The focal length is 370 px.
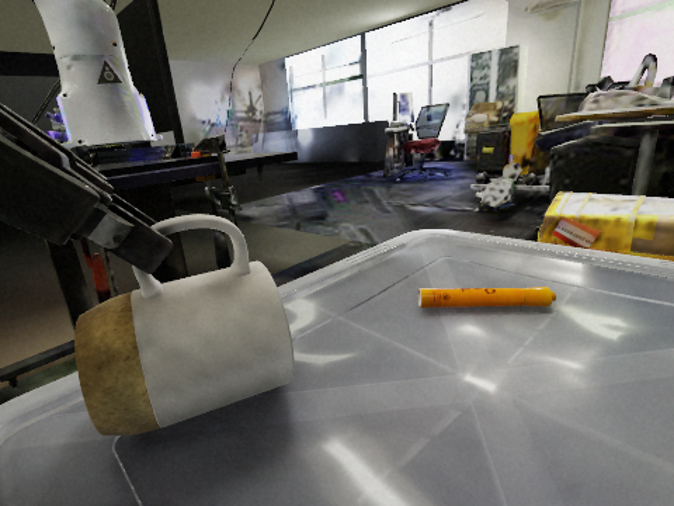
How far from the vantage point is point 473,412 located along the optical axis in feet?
0.778

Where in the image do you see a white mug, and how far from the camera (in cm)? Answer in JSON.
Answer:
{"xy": [180, 377], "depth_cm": 19.4}

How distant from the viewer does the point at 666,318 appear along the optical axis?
0.331 metres

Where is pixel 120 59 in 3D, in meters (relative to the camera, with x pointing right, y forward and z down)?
(-0.374, 0.599, -0.332)

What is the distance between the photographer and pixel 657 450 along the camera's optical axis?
0.684 ft

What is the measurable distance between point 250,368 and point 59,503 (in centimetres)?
11.6

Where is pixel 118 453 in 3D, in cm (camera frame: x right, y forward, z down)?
(-13.0, 20.6, 11.9)

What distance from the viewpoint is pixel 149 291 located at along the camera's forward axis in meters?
0.206

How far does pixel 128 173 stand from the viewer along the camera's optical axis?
1.780 ft

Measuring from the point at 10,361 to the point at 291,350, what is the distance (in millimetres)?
1805

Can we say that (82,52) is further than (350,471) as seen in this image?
Yes

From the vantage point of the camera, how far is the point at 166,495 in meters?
0.185

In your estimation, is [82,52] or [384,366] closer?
[384,366]

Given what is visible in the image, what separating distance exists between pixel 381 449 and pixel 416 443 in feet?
0.068

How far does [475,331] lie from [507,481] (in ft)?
0.473

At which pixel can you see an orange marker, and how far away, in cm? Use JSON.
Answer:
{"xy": [438, 294], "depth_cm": 35.7}

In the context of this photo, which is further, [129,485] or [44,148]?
[129,485]

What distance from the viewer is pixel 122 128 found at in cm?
60.3

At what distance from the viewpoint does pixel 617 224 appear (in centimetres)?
113.5
